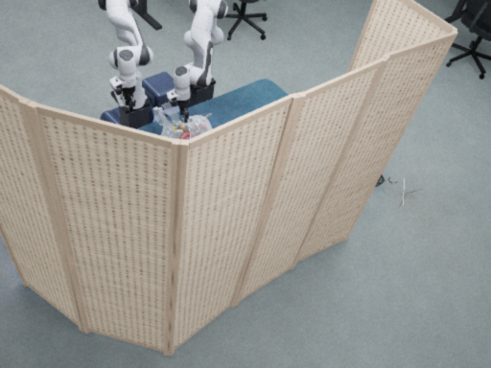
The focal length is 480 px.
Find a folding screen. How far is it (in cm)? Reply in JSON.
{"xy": [291, 172], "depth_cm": 215.0}
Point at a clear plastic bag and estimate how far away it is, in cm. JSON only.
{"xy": [171, 133], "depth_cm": 274.1}
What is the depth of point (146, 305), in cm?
240.7
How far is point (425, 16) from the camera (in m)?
2.305
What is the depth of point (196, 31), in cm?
262.0
